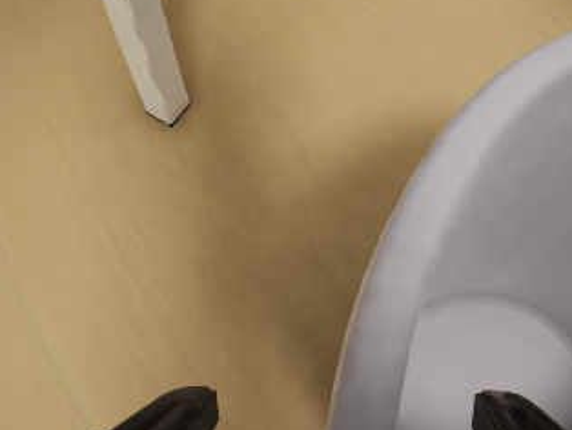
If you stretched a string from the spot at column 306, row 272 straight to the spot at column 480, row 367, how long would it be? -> ~13.1 centimetres
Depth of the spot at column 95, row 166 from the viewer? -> The camera is 35.1 centimetres from the spot at column 95, row 166.
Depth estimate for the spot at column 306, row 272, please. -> The depth is 31.8 centimetres.
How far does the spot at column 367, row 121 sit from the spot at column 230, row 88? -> roughly 11.2 centimetres
